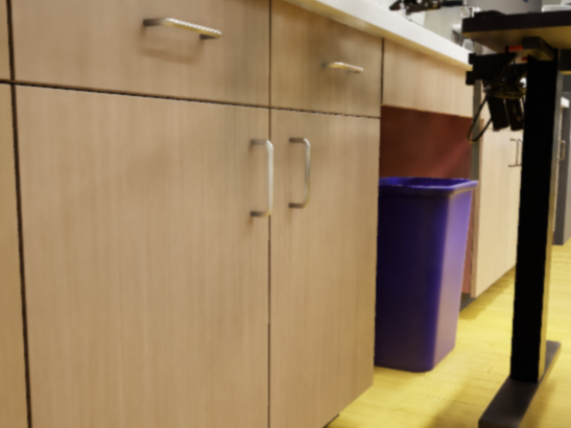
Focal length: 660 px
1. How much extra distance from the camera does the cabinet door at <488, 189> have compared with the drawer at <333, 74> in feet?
About 3.6 feet
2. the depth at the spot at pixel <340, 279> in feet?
About 4.0 feet
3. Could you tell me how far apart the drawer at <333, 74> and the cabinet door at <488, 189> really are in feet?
About 4.2 feet
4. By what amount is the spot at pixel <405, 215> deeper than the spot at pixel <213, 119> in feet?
About 2.7 feet
